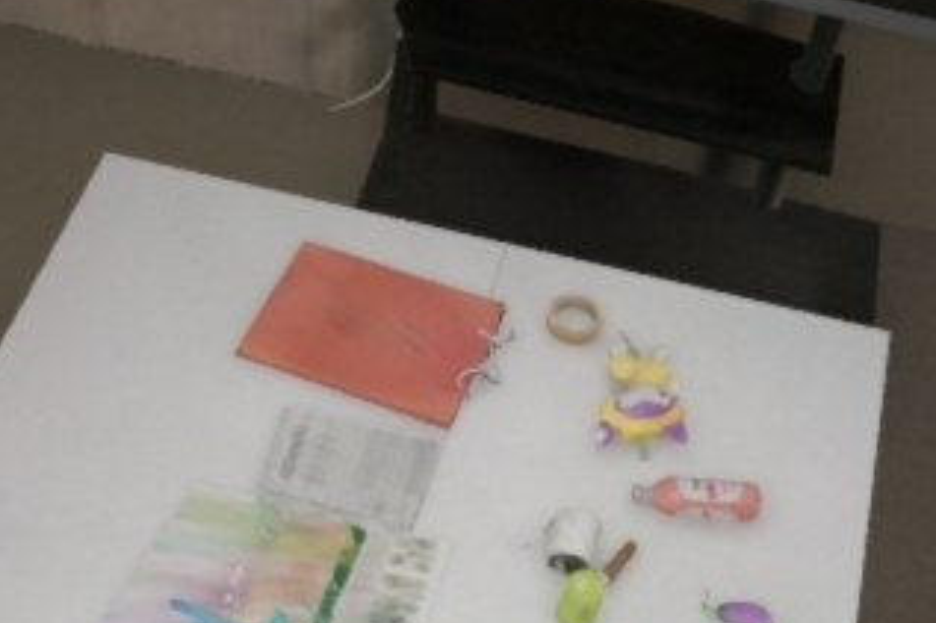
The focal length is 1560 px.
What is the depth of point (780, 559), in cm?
248.4
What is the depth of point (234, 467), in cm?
247.7
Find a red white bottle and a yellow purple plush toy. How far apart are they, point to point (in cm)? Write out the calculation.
Red white bottle: pixel (674, 491), depth ≈ 246.5 cm
Yellow purple plush toy: pixel (642, 420), depth ≈ 253.0 cm
Difference across the image ≈ 12.3 cm
Depth difference = 253.0 − 246.5 = 6.5 cm
Total distance = √(difference across the image² + depth difference²) = √(12.3² + 6.5²) = 13.9 cm
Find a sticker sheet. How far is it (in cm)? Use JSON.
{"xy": [394, 580], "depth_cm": 238.4}
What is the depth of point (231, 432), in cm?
251.6
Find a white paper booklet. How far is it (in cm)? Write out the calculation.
Location: (370, 465)
Opposite edges: (272, 446), (423, 484)
Apparent size = √((423 − 272)² + (484 − 446)²) = 156 px
True size ≈ 25.0 cm
Distance = focal length × true size / apparent size = 1560 × 25.0 / 156 = 250.0 cm
